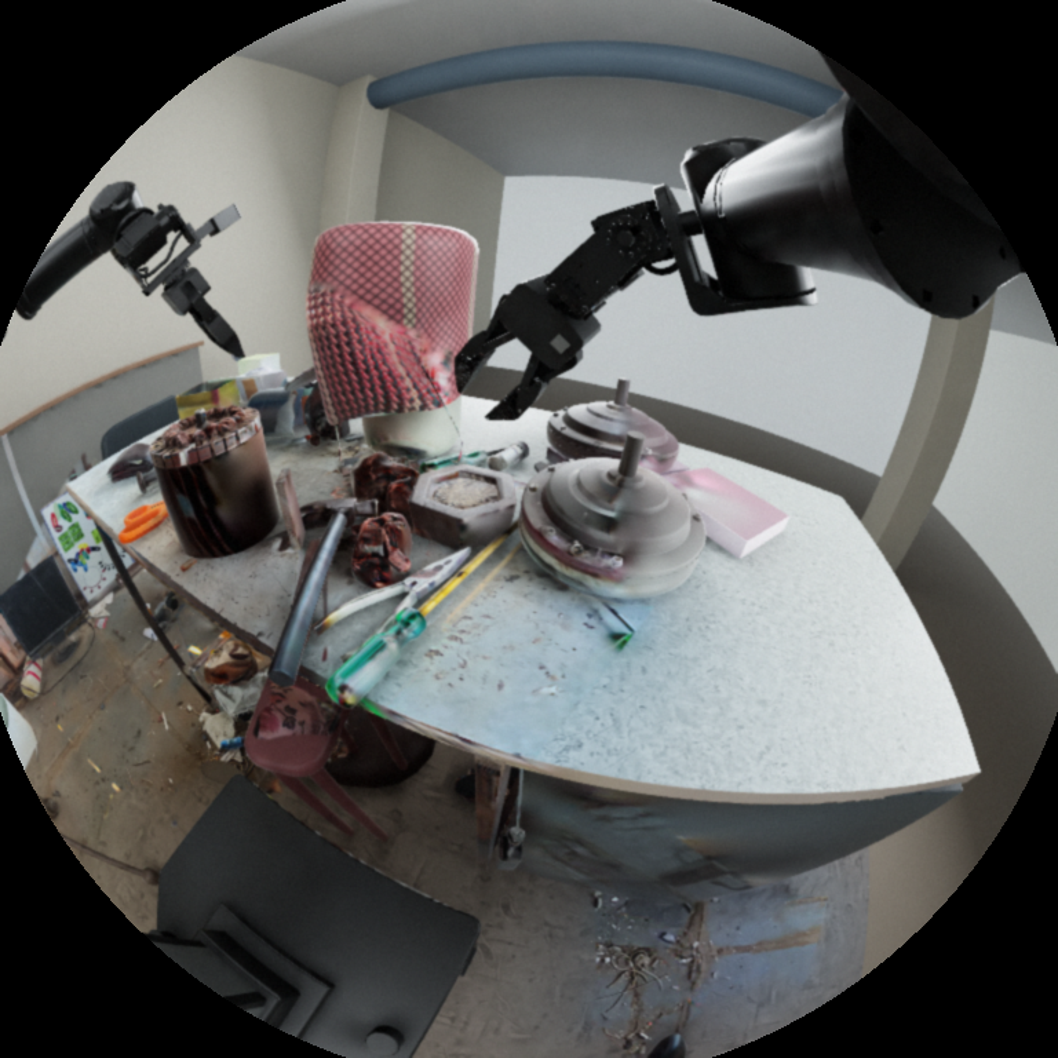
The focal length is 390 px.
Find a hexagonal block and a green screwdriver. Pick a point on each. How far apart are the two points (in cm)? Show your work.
Hexagonal block: pixel (482, 513), depth ≈ 35.7 cm
Green screwdriver: pixel (378, 655), depth ≈ 23.4 cm
Offset in the image plane ≈ 11.4 cm
Depth offset = 35.7 - 23.4 = 12.3 cm
Distance = sqrt(offset in the image plane^2 + depth offset^2) = sqrt(11.4^2 + 12.3^2) = 16.8 cm
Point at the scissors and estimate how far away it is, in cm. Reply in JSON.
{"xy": [148, 520], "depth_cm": 33.3}
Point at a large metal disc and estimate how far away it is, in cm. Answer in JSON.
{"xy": [573, 502], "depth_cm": 34.6}
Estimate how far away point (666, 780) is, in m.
0.198
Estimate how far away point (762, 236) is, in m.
0.128
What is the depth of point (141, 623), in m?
1.008
